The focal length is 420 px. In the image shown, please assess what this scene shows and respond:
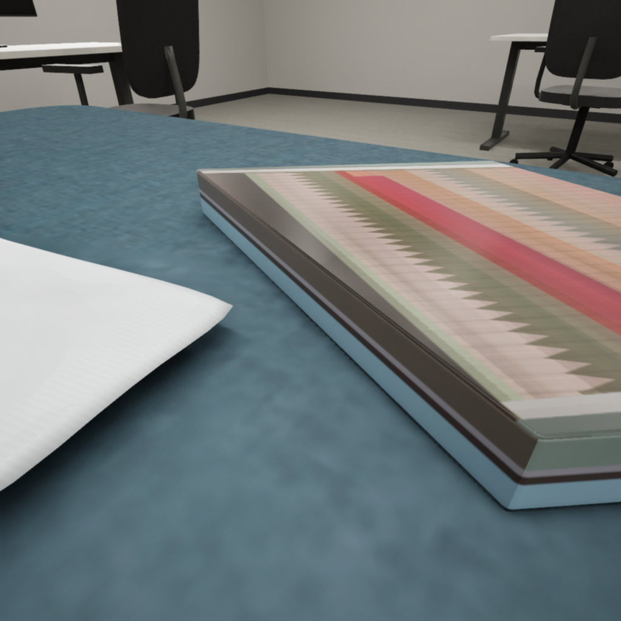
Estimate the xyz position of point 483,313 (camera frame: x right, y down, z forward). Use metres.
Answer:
(0.042, 0.001, 0.102)

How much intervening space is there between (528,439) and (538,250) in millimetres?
77

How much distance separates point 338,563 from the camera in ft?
0.25

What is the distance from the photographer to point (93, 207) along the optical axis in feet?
0.75

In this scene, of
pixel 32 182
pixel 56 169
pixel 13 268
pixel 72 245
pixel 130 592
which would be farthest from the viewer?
pixel 56 169

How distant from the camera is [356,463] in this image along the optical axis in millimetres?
94

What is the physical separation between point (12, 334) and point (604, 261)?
0.16 metres

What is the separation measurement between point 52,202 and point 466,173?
0.22 m

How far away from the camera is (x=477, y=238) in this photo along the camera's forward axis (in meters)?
0.14

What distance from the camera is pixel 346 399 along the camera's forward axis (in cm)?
11.0

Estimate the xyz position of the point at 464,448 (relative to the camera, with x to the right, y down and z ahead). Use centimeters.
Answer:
(3.3, 2.9, 8.9)

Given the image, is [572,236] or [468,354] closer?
[468,354]

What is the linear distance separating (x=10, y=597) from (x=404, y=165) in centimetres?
20.7

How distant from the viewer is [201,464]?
9.4 centimetres

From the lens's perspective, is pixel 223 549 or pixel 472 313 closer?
pixel 223 549

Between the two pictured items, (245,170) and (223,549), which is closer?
(223,549)

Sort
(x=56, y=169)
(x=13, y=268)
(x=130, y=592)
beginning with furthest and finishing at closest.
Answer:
(x=56, y=169)
(x=13, y=268)
(x=130, y=592)

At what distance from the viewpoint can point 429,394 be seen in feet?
0.31

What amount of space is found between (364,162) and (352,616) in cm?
27.6

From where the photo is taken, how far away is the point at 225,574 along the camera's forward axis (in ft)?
0.25

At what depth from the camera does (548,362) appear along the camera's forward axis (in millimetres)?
87

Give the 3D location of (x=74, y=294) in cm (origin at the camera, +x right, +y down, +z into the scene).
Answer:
(-7.0, -0.5, 12.5)
